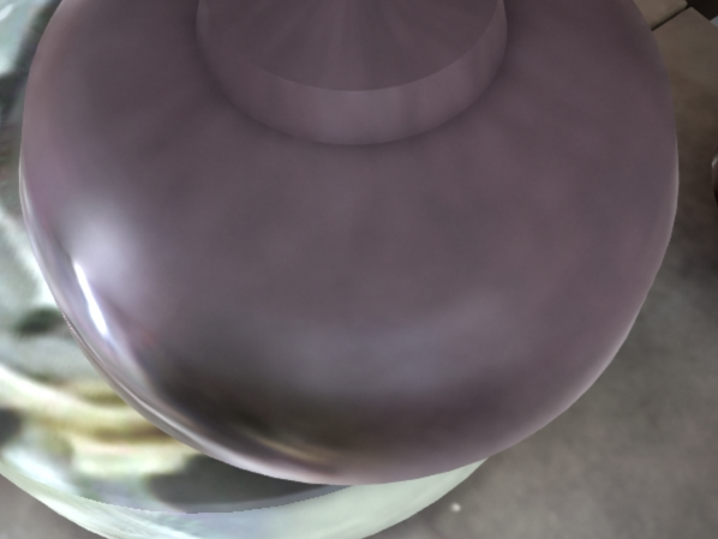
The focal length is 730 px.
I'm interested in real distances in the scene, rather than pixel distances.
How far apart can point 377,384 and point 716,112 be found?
0.30 m

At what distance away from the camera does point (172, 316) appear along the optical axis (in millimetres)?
153

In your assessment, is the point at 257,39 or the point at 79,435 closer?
the point at 257,39

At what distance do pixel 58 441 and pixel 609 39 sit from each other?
0.617 ft

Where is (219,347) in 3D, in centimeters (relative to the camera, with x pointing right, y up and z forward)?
(-2.9, -1.6, 15.1)

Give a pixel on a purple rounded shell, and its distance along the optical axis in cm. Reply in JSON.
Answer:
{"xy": [249, 155], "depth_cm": 15.4}

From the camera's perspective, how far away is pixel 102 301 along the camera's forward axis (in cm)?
16.1

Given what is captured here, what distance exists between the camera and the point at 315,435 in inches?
6.34

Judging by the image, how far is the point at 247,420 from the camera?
6.36 inches

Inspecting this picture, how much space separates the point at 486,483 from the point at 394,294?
161 mm

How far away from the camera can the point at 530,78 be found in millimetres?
165

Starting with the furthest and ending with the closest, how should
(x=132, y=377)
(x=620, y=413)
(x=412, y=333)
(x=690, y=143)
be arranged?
(x=690, y=143) > (x=620, y=413) > (x=132, y=377) > (x=412, y=333)

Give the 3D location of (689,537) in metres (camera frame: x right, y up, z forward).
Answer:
(0.126, -0.102, 0.271)

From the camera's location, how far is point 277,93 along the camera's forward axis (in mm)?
149

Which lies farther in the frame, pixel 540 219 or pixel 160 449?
pixel 160 449

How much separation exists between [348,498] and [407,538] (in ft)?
0.19

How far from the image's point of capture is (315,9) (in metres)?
0.15

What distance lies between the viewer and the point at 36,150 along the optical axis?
173 millimetres
